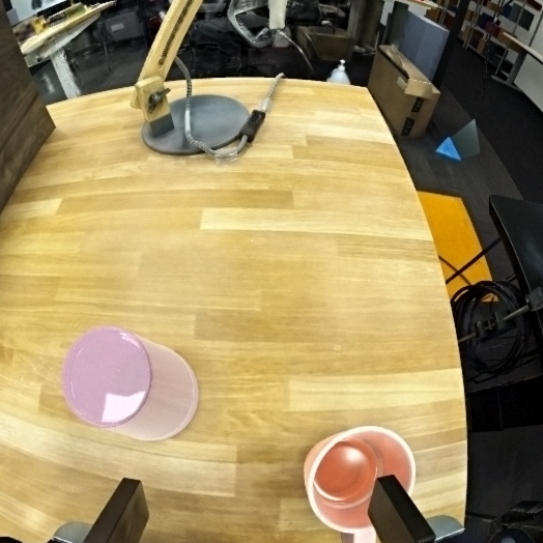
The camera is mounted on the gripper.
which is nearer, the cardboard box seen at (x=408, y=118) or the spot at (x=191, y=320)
spot at (x=191, y=320)
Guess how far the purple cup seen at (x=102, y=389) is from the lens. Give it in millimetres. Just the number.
126
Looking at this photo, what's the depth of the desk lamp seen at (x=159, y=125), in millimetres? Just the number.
320
